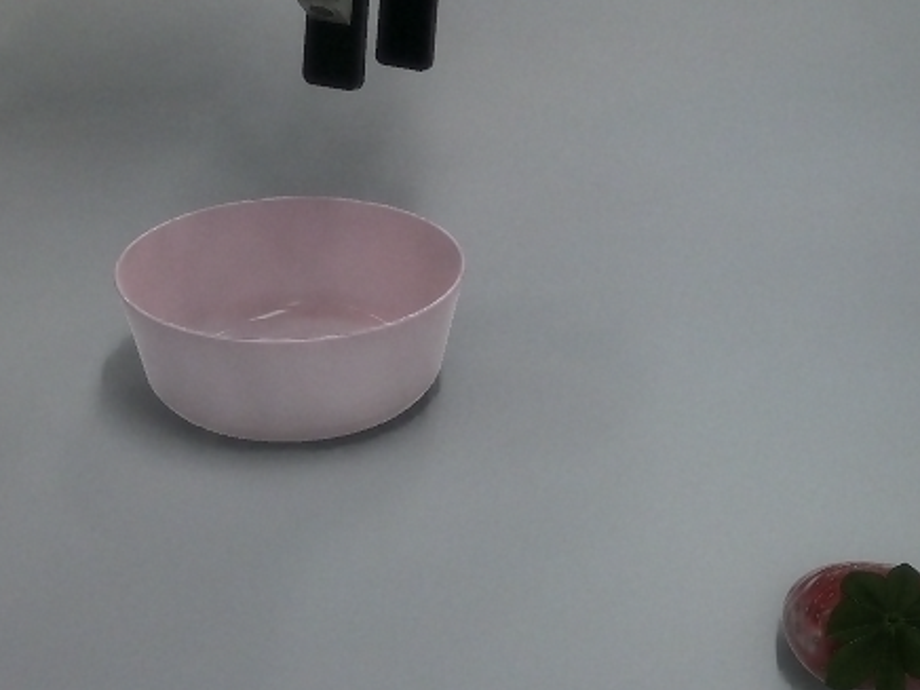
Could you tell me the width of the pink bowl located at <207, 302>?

Approx. 10.6 centimetres.

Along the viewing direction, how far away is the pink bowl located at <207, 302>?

Approx. 71.5 centimetres.

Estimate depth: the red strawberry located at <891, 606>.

Approx. 50.3 centimetres.

